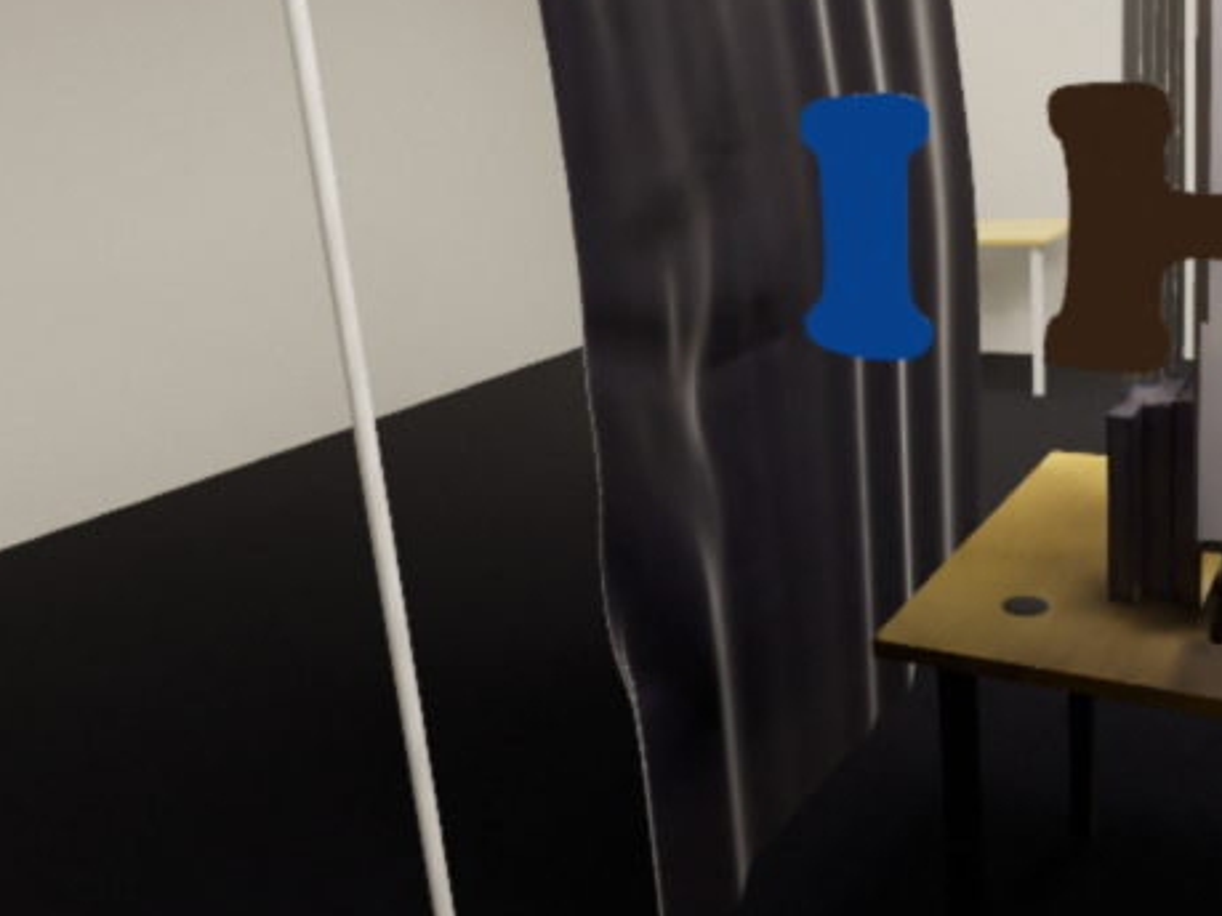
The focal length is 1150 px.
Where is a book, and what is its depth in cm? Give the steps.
Location: (1124, 443)
Opposite edges: (1116, 601), (1132, 386)
Span in the image = sqrt((1132 - 1116)**2 + (601 - 386)**2) = 216 px
True span ~ 28.5 cm
Distance from the camera = focal length * true span / span in the image = 1150 * 28.5 / 216 = 151.7 cm
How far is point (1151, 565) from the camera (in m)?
1.49
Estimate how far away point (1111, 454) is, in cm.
145.2
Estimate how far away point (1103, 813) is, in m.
2.27
